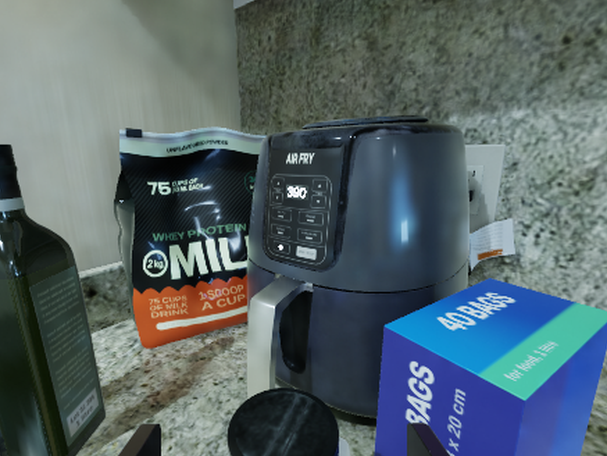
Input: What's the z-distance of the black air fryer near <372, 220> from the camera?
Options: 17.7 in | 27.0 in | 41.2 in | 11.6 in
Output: 11.6 in
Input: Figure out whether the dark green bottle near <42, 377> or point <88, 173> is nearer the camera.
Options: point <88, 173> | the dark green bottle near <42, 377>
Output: the dark green bottle near <42, 377>
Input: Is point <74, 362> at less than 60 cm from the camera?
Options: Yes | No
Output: Yes
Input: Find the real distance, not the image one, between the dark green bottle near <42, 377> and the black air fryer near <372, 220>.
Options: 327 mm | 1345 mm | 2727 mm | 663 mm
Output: 327 mm
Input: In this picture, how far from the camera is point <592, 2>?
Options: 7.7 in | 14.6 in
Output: 14.6 in
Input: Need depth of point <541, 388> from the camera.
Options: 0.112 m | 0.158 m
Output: 0.158 m
